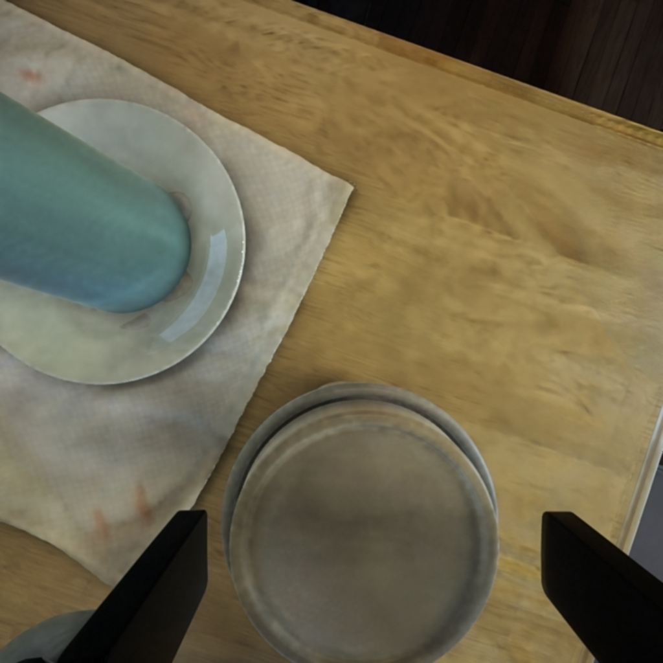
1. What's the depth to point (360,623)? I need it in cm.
9.1 centimeters
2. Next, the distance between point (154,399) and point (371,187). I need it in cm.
20.1 centimeters
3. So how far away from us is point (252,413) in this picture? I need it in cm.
21.0 centimeters
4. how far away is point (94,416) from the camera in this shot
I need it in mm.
205 millimeters
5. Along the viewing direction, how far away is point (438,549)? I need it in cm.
9.2 centimeters
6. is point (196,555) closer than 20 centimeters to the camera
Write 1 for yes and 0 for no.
1
